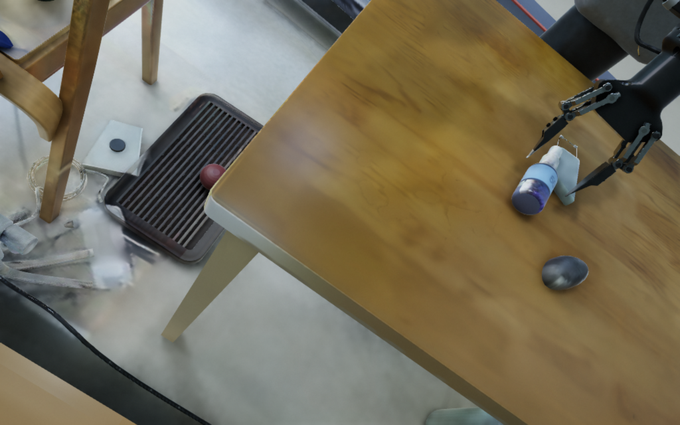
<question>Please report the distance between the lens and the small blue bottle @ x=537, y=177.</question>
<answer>About 56.0 cm</answer>
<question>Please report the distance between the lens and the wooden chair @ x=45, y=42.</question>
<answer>About 80.3 cm</answer>
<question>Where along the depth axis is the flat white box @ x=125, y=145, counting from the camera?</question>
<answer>About 114.9 cm</answer>
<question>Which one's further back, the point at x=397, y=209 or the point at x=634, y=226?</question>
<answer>The point at x=634, y=226</answer>
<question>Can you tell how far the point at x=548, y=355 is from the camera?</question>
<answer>About 50.4 cm</answer>
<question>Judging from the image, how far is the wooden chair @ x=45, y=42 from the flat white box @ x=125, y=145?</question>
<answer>About 37.0 cm</answer>
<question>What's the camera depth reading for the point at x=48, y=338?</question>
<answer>About 95.2 cm</answer>
